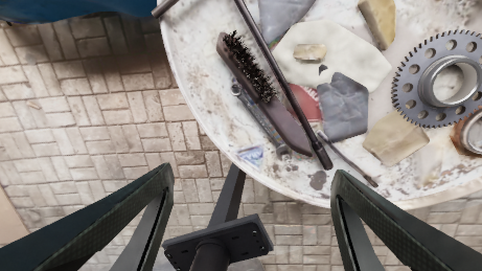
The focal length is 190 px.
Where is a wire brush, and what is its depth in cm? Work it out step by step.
Position in the image: (224, 48)
Opposite edges: (221, 32), (306, 155)
Apparent size = sqrt((306 - 221)**2 + (155 - 32)**2) = 150 px
Physical size ~ 20.1 cm
Distance = focal length * physical size / apparent size = 190 * 20.1 / 150 = 25.5 cm
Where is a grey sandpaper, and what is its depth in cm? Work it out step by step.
Position in the image: (344, 93)
Opposite edges: (340, 72), (348, 137)
Apparent size = sqrt((348 - 340)**2 + (137 - 72)**2) = 65 px
Physical size ~ 9.3 cm
Distance = focal length * physical size / apparent size = 190 * 9.3 / 65 = 27.2 cm
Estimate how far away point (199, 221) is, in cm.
148.8
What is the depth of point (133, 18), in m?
1.04
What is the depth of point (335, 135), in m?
0.27
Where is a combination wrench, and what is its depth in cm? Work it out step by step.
Position in the image: (274, 142)
Opposite edges: (231, 85), (283, 154)
Apparent size = sqrt((283 - 231)**2 + (154 - 85)**2) = 86 px
Physical size ~ 12.8 cm
Distance = focal length * physical size / apparent size = 190 * 12.8 / 86 = 28.3 cm
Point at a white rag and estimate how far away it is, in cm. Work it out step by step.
Position in the image: (335, 37)
Opposite edges: (273, 49), (386, 60)
Apparent size = sqrt((386 - 273)**2 + (60 - 49)**2) = 114 px
Physical size ~ 14.1 cm
Distance = focal length * physical size / apparent size = 190 * 14.1 / 114 = 23.5 cm
